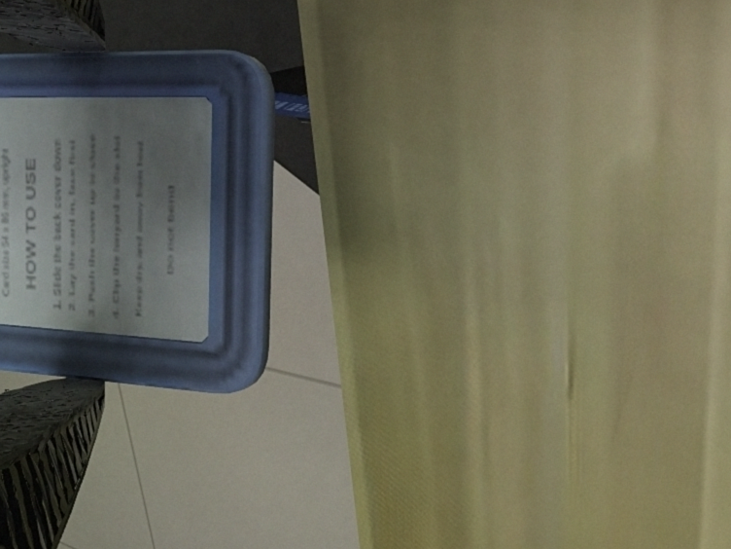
Depth reading at point 104,464? I need it in metres. Round it. Answer in a sentence.

Along the camera's viewing axis, point 104,464 is 1.8 m out.

the blue badge holder near 48,209 further from lens than point 229,485

no

How far into the scene is point 288,213, counting from the camera? I need it in metres. Round it. Answer in a sentence.

Looking through the camera, point 288,213 is about 1.3 m away.

Which is farther from the spot the photo was taken from, point 156,313 or point 172,495? Answer in a sentence.

Of point 156,313 and point 172,495, the camera is farther from point 172,495.

